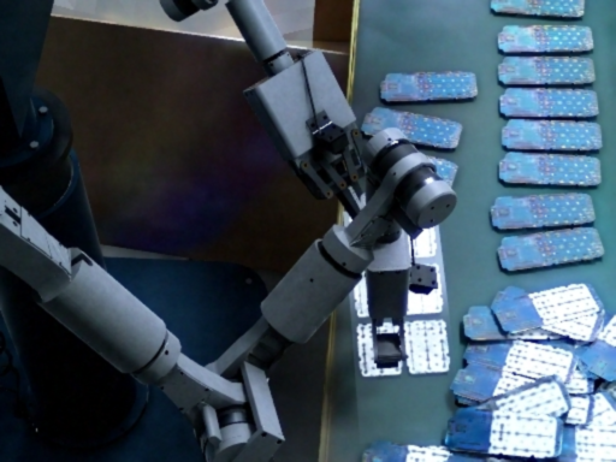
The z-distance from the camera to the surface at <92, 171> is 2.51 m.
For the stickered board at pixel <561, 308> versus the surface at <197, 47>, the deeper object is the surface at <197, 47>.
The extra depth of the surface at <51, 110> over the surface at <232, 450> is 0.42 m.
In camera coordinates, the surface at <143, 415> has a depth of 2.21 m.
